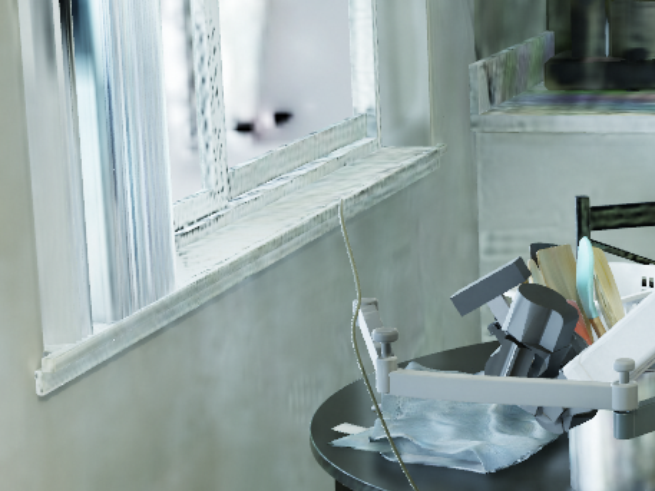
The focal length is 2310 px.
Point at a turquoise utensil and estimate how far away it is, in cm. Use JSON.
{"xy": [582, 261], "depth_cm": 279.0}
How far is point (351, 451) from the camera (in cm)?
297.5
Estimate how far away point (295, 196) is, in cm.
413.7
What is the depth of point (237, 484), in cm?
369.6
